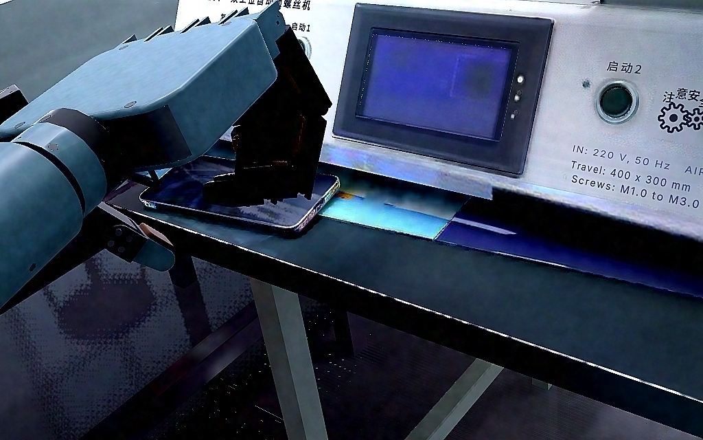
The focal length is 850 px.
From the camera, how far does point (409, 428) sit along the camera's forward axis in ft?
4.58

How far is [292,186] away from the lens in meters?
0.42

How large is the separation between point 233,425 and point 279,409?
84mm

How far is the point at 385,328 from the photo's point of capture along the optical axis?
5.341 feet

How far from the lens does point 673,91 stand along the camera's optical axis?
18.04 inches

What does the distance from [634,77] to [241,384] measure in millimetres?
1195

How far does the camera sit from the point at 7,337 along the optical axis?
1.77m

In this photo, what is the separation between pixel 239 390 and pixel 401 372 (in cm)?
29.7

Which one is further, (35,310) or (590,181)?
(35,310)

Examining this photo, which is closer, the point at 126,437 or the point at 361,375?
the point at 126,437

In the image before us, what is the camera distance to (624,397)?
43.5 centimetres

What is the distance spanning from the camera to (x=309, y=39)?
1.996ft

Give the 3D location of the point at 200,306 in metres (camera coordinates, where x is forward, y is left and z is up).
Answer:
(1.774, 0.318, -0.182)

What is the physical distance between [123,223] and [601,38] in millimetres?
287

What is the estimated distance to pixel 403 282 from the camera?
520 mm

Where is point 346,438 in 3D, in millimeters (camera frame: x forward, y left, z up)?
(1395, 8, -361)

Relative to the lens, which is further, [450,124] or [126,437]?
[126,437]
